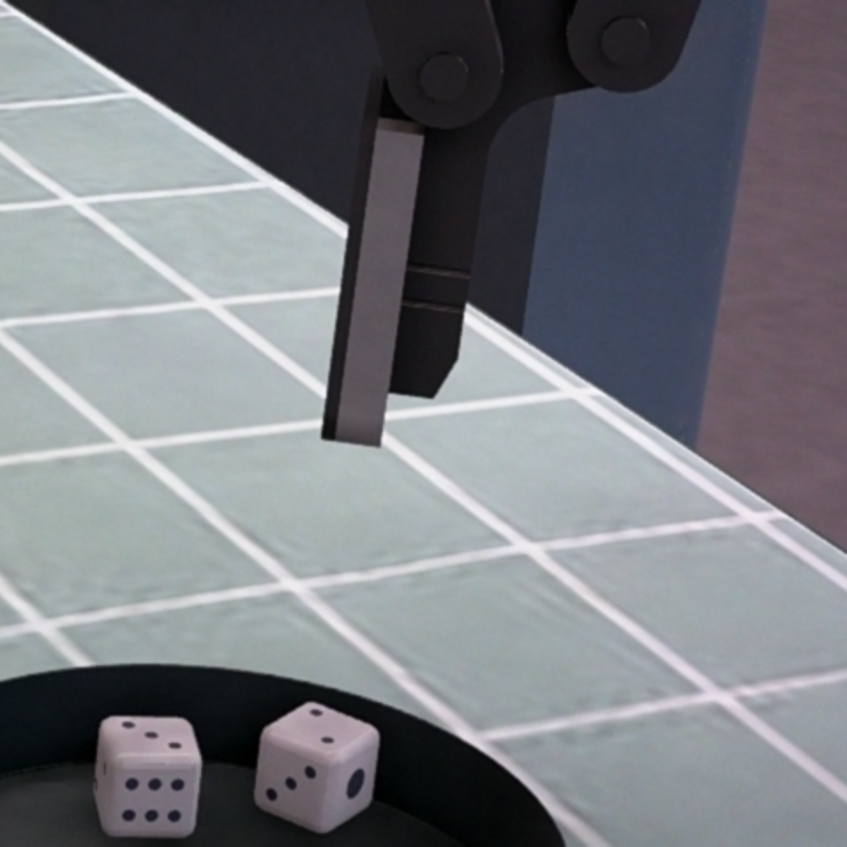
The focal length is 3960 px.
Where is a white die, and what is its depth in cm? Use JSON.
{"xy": [136, 803], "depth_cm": 46.8}
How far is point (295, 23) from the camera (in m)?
0.877
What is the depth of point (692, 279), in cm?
124.7
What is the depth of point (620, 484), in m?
0.593
